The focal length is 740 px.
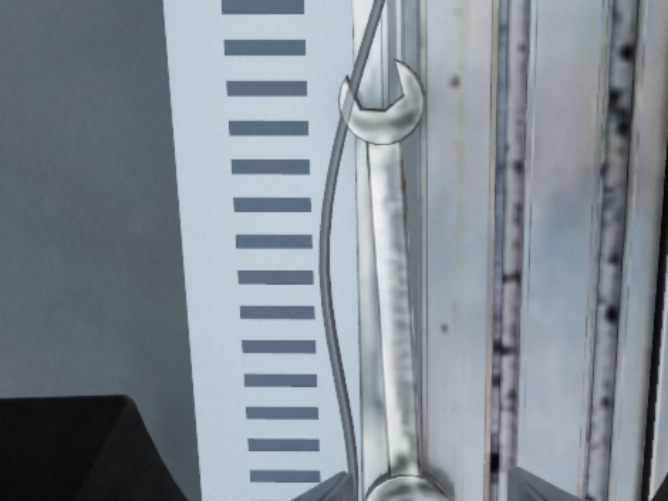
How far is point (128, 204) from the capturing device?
22.6 cm

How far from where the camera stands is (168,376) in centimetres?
24.3

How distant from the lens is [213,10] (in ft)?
0.645

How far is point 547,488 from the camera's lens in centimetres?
12.6

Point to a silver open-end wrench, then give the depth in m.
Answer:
(381, 162), 0.201 m

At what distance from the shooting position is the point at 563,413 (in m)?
0.227

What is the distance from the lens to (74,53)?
21.4 centimetres

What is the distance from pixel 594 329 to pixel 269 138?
0.116 m

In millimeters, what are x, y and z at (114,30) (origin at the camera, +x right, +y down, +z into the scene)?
(-61, -62, 211)

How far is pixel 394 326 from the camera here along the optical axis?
0.216 metres

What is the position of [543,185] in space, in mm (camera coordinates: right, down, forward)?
(60, -19, 206)

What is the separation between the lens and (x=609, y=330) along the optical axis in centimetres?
22.8
